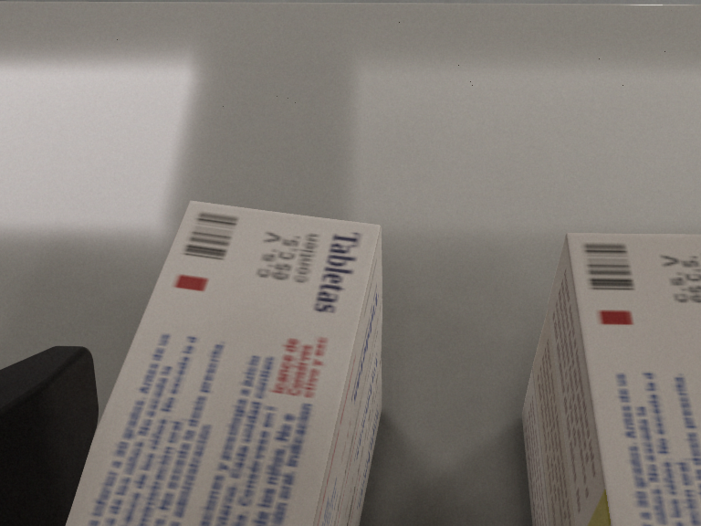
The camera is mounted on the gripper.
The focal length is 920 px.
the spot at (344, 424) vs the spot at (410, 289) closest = spot at (344, 424)
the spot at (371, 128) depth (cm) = 33
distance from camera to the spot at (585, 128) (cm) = 32
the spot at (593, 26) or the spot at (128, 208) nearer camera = spot at (128, 208)
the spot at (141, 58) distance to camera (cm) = 35
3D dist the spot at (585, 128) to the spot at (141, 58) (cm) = 17
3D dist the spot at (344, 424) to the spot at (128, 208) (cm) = 16
